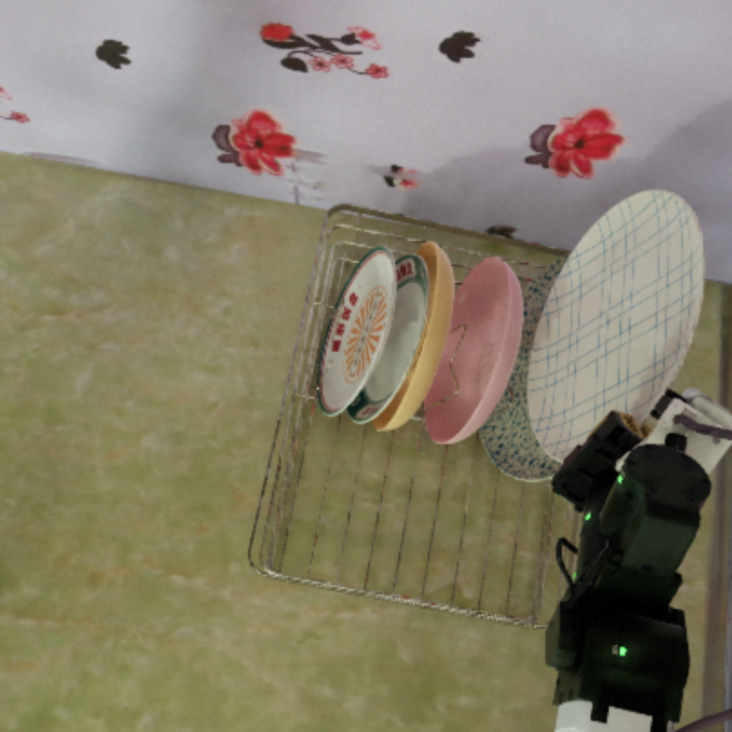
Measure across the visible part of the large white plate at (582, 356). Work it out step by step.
True size: about 24.9 cm
Opposite edges: (559, 461), (673, 193)
Apparent size = sqrt((673 - 559)^2 + (461 - 193)^2) = 291 px
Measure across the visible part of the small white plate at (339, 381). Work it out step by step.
True size: about 18.0 cm
Opposite edges: (329, 416), (386, 246)
Apparent size = sqrt((386 - 329)^2 + (416 - 246)^2) = 179 px
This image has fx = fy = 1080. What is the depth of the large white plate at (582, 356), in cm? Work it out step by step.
Distance from the camera = focal length * true size / apparent size = 1080 * 24.9 / 291 = 92.4 cm
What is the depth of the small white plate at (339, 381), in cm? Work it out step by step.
Distance from the camera = focal length * true size / apparent size = 1080 * 18.0 / 179 = 108.6 cm
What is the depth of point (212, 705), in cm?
108.1
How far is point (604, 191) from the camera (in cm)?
113.6
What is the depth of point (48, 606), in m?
1.09
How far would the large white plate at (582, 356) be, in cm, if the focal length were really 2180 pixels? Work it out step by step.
Distance from the camera = focal length * true size / apparent size = 2180 * 24.9 / 291 = 186.5 cm
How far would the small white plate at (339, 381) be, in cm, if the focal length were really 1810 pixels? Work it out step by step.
Distance from the camera = focal length * true size / apparent size = 1810 * 18.0 / 179 = 182.0 cm
